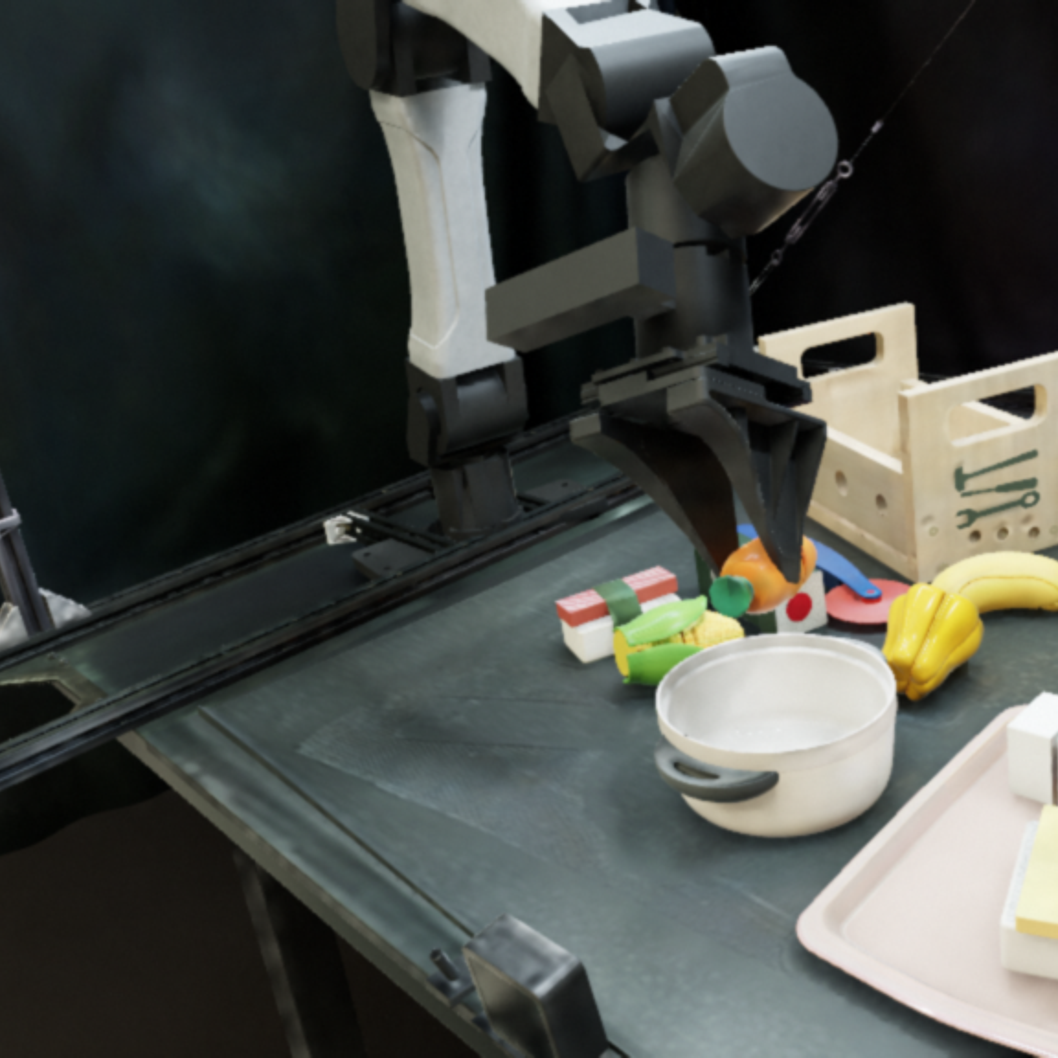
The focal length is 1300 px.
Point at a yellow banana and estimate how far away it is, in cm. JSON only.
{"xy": [1035, 590], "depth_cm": 76.5}
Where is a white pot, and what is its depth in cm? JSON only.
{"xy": [816, 713], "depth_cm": 69.1}
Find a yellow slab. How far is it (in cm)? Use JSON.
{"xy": [1046, 902], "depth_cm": 49.4}
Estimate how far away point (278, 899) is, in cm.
105.1
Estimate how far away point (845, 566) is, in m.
0.846
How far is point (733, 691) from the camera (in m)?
0.692
